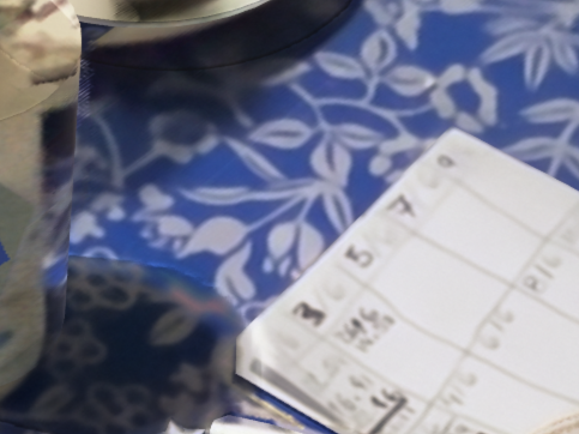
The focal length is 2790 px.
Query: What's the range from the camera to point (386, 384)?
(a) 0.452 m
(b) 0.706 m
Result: b
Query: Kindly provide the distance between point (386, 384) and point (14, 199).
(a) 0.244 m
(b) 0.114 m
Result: b
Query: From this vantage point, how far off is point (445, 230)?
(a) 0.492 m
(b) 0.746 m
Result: b
